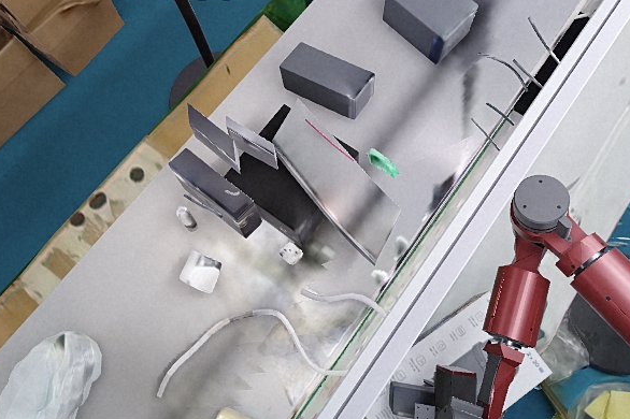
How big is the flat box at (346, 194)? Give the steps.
Real size ≈ 22.2 cm
Edges: (281, 125), (388, 239)
Apparent size = √((388 - 281)² + (239 - 125)²) = 156 px
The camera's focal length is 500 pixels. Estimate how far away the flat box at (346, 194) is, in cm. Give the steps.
Depth = focal length · real size / apparent size = 500 · 22.2 / 156 = 71.2 cm
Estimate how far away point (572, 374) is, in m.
1.712
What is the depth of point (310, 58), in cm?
79.9
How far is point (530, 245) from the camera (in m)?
0.723
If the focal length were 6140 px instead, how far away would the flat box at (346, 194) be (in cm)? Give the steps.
Depth = focal length · real size / apparent size = 6140 · 22.2 / 156 = 873.8 cm
